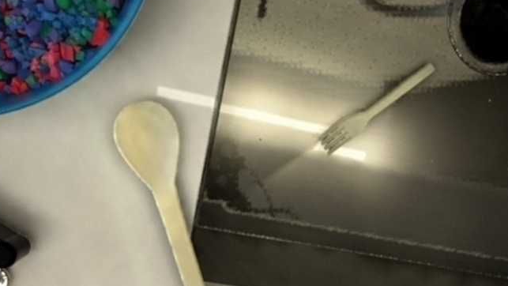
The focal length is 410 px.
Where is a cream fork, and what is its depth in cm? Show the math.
Location: (346, 126)
Opposite edges: (322, 145), (434, 69)
Size in the image = √((434 - 322)² + (145 - 69)²) = 135 px
Physical size ≈ 14.6 cm
Depth = focal length · physical size / size in the image = 410 · 14.6 / 135 = 44.3 cm
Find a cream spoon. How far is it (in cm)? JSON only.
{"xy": [144, 147], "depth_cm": 24.0}
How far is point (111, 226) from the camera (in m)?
0.244
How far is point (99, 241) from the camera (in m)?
0.244
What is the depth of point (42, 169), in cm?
23.7
